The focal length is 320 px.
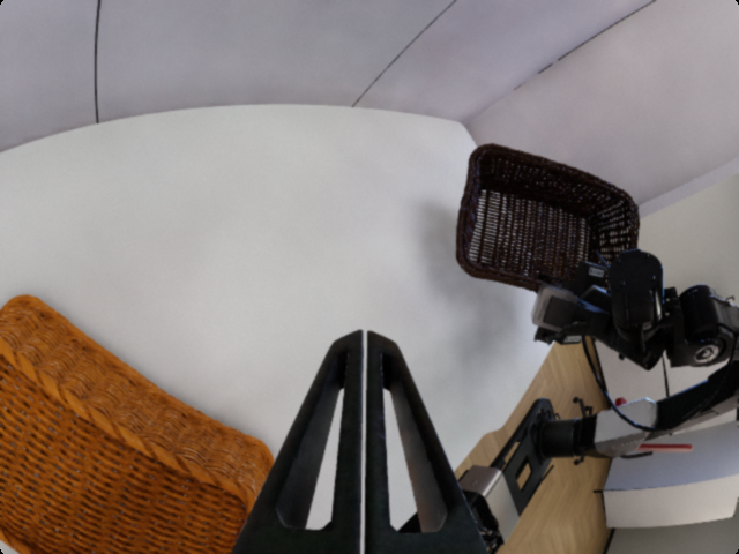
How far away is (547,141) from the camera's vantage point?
24.61 inches

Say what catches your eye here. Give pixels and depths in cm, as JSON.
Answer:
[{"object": "orange brown basket", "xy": [43, 344], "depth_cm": 13.2}, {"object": "dark brown basket", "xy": [485, 152], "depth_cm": 39.6}]

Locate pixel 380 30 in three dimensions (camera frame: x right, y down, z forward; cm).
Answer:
(1.5, -32.8, 33.2)

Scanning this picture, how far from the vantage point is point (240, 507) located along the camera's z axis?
0.523 feet

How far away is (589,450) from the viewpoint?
1.338ft

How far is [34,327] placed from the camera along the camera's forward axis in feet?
0.448

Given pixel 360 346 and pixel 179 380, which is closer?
pixel 360 346

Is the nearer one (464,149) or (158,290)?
(158,290)

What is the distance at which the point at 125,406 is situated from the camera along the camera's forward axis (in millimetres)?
158

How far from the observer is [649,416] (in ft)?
1.053

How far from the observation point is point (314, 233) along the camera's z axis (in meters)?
0.366

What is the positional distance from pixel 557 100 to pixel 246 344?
784 mm

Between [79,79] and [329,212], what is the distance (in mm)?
341

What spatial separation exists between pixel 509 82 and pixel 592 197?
367 mm

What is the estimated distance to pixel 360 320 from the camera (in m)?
0.366

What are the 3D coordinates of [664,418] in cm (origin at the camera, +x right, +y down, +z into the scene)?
(44.8, 21.5, 29.6)

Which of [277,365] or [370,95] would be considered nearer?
[277,365]

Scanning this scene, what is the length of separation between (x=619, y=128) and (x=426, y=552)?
800mm
